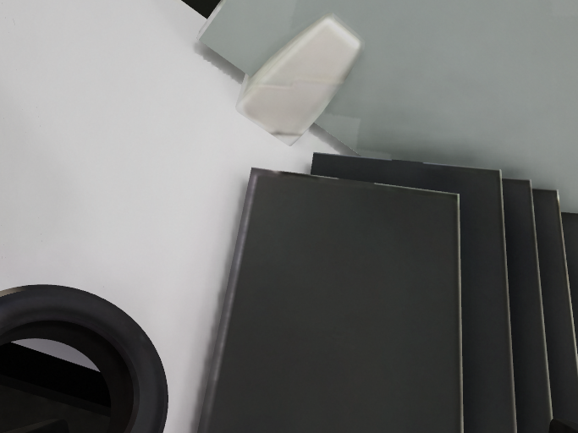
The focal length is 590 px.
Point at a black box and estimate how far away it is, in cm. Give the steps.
Pixel: (312, 420)
Edge pixels: (203, 398), (462, 398)
Apparent size = 462 − 203 = 259 px
Actual size ≈ 9.4 cm
Depth = focal length × actual size / apparent size = 590 × 9.4 / 259 = 21.4 cm
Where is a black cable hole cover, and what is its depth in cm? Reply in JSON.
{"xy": [133, 430], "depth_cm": 19.8}
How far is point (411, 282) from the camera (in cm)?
23.9
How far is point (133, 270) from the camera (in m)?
0.22
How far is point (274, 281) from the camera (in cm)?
23.3
